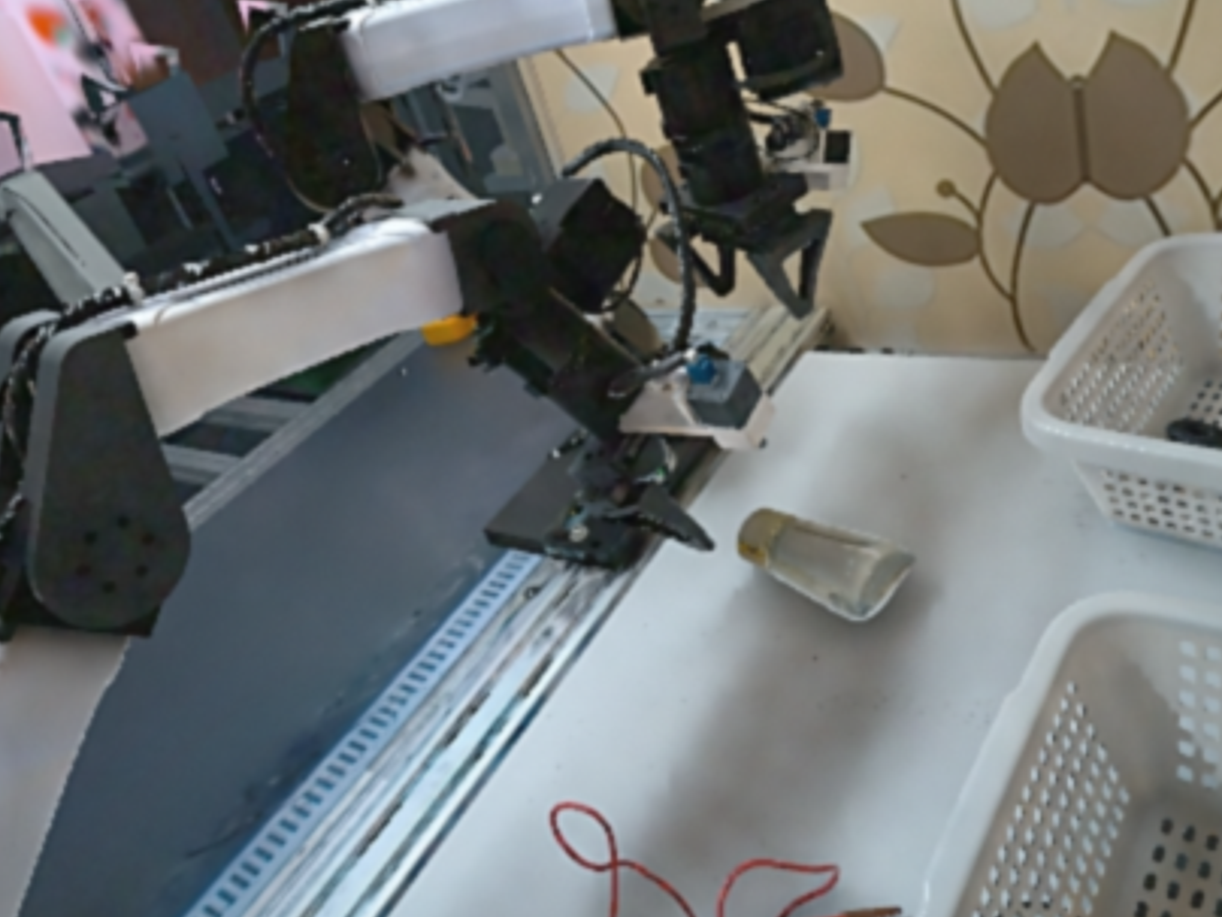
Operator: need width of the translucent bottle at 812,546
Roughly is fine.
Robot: Approx. 5 cm
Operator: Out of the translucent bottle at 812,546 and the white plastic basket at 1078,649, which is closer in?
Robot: The white plastic basket
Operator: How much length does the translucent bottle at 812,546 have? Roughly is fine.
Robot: Approx. 9 cm
